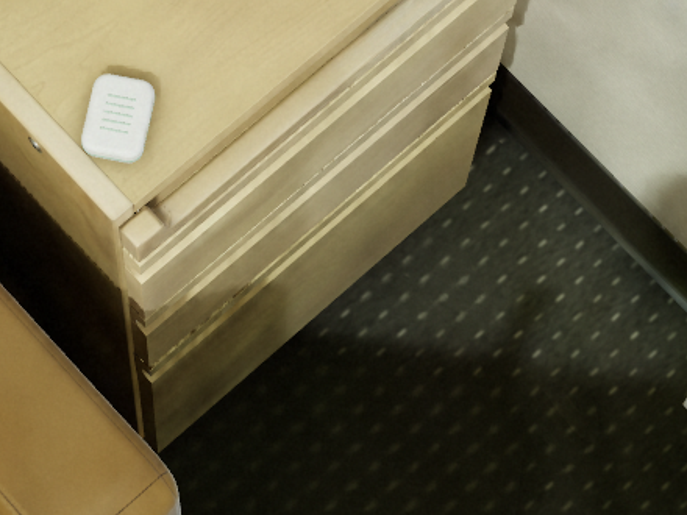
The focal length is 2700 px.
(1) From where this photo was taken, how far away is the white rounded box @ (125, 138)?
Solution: Approx. 182 cm.
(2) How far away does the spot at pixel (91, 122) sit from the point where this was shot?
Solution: Approx. 183 cm.
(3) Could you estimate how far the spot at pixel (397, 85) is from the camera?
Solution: Approx. 202 cm.
